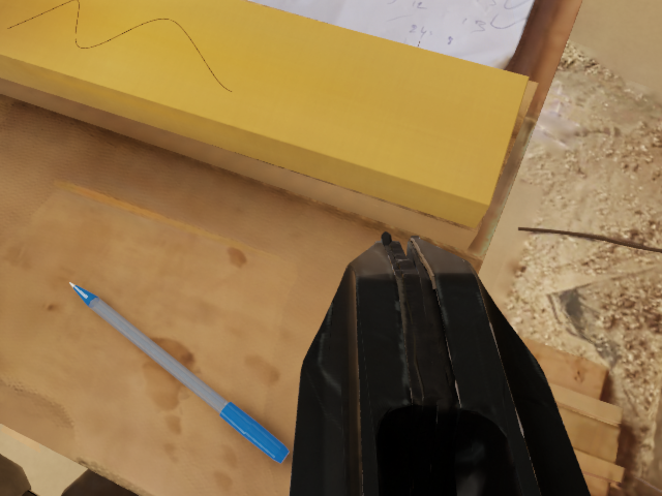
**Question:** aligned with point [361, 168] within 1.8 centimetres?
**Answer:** nope

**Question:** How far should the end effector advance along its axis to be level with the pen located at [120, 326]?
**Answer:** 9.8 centimetres

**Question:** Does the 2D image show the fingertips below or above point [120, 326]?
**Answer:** above

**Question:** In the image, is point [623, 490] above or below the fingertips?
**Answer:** below

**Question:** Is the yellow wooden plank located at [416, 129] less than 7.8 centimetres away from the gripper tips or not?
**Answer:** nope

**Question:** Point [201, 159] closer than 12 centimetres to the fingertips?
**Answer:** nope

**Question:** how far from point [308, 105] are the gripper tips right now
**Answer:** 14.4 centimetres

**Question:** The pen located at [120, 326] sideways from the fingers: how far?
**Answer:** 12.8 centimetres to the left

